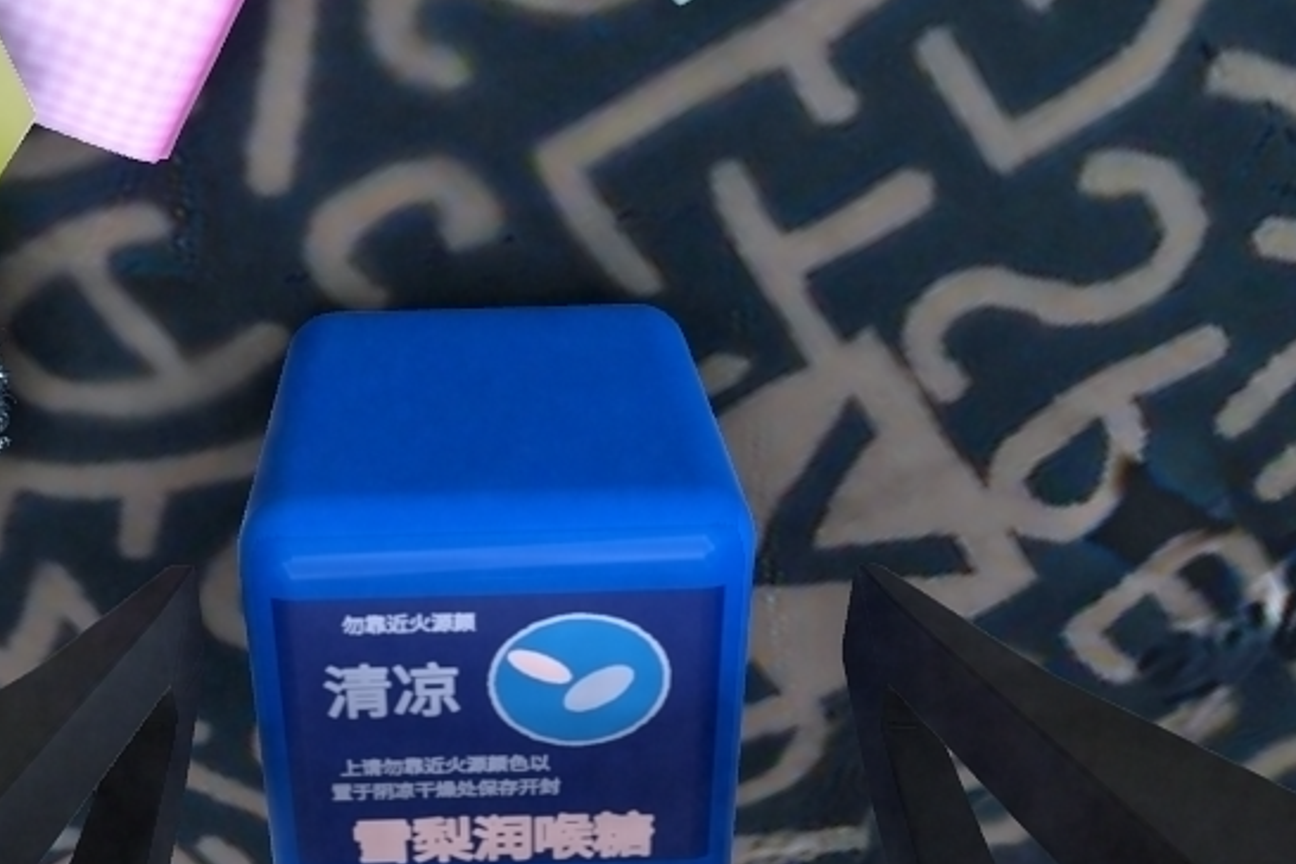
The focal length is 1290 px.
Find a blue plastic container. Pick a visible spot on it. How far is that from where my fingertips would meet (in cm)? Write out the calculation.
Where the fingertips would meet: at (524, 606), depth ≈ 15.4 cm
Blue plastic container: at (483, 611), depth ≈ 12.8 cm
Ahead = object depth − fingertip depth = 12.8 − 15.4 = -2.6 cm
Right of the fingertips ≈ -0.5 cm
Down from the fingertips ≈ -0.6 cm
Distance = √(ahead² + right² + down²) = √((-2.6)² + (-0.5)² + (-0.6)²) = 2.7 cm
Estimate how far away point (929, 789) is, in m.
0.136
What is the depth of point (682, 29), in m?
0.162
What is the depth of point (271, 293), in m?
0.176
